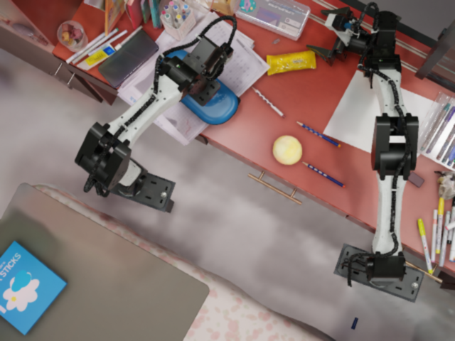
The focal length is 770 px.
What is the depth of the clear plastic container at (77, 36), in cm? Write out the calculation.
Actual span ≈ 9.1 cm
Edge pixels: (61, 24), (85, 48)
Span in the image = sqrt((85 - 61)^2 + (48 - 24)^2) = 34 px
Distance from the camera = focal length * actual span / span in the image = 770 * 9.1 / 34 = 206.1 cm
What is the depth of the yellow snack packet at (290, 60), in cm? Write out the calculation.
Actual span ≈ 4.6 cm
Edge pixels: (289, 53), (292, 70)
Span in the image = sqrt((292 - 289)^2 + (70 - 53)^2) = 17 px
Distance from the camera = focal length * actual span / span in the image = 770 * 4.6 / 17 = 208.4 cm
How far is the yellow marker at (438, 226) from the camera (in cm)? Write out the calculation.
Actual span ≈ 13.9 cm
Edge pixels: (437, 253), (441, 197)
Span in the image = sqrt((441 - 437)^2 + (253 - 197)^2) = 56 px
Distance from the camera = focal length * actual span / span in the image = 770 * 13.9 / 56 = 191.1 cm
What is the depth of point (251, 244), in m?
2.698
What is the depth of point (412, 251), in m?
1.994
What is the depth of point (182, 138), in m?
1.963
